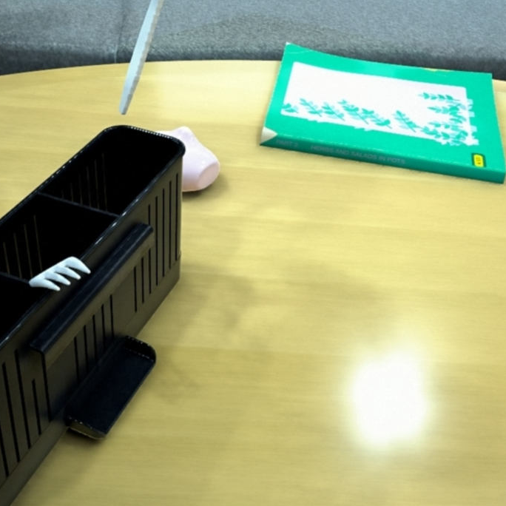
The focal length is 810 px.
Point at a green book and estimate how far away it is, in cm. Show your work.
Location: (378, 113)
Opposite edges: (273, 93), (499, 129)
Apparent size = sqrt((499 - 273)^2 + (129 - 93)^2) = 229 px
Physical size ≈ 22.9 cm
Distance = focal length * physical size / apparent size = 810 * 22.9 / 229 = 81.0 cm
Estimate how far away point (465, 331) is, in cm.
58.7
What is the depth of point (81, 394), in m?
0.486
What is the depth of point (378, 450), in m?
0.494
